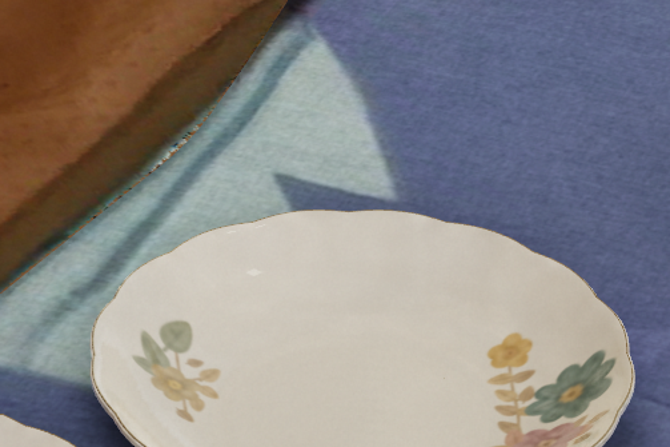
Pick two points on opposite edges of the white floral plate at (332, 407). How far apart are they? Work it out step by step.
Real span ≈ 11.3 cm
Edge pixels: (90, 371), (633, 371)
Span in the image = 633 - 90 = 543 px
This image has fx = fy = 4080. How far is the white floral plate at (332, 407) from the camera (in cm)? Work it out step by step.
Distance from the camera = focal length · real span / span in the image = 4080 · 11.3 / 543 = 84.9 cm
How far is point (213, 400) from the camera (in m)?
0.861
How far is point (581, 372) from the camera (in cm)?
86.5
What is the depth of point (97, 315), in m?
0.858
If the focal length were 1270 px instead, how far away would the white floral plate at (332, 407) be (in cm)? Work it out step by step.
Distance from the camera = focal length · real span / span in the image = 1270 · 11.3 / 543 = 26.4 cm
